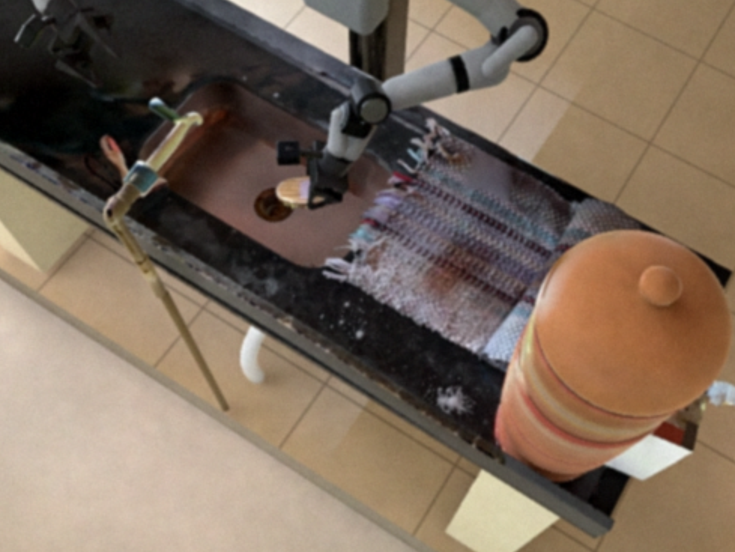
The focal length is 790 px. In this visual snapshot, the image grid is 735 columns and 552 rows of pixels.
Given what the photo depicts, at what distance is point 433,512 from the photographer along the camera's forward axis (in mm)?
2089

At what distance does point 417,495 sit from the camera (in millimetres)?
2109

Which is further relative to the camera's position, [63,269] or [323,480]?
[63,269]

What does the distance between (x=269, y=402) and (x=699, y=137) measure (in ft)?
5.54

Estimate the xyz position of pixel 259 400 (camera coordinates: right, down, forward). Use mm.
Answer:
(-303, 352, 2229)

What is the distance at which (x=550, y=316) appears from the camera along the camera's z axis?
0.91m

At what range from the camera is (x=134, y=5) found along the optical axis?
1810 mm

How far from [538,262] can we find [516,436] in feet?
1.44

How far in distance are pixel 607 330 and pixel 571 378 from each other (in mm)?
73

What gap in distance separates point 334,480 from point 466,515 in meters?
0.48

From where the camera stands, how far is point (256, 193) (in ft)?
5.79

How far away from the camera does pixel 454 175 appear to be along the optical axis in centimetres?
160.8

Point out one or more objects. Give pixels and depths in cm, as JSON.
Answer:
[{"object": "clay lid", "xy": [671, 330], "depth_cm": 85.5}, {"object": "large terracotta water filter", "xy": [544, 426], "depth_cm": 105.3}, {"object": "beige pipe tap", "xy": [142, 176], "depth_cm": 129.3}]

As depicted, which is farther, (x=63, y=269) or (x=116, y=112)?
(x=63, y=269)

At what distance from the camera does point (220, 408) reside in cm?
221.9

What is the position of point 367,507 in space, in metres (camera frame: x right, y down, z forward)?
(0.000, 0.627, 2.114)

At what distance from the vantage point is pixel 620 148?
2625 mm

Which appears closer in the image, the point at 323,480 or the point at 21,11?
the point at 21,11
